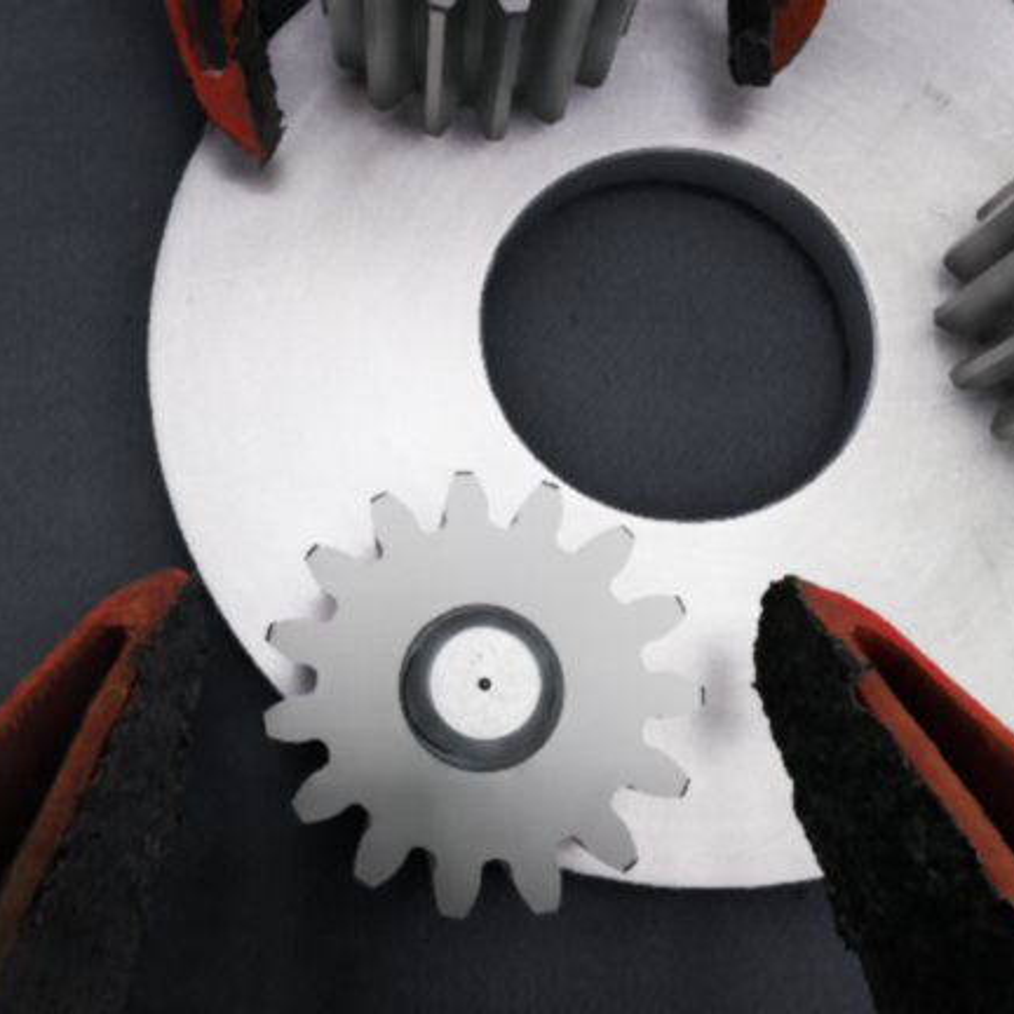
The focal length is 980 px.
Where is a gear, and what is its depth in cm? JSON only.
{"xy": [524, 801], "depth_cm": 9.1}
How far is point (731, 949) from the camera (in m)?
0.120
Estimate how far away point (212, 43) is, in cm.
14.5
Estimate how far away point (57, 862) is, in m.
0.064
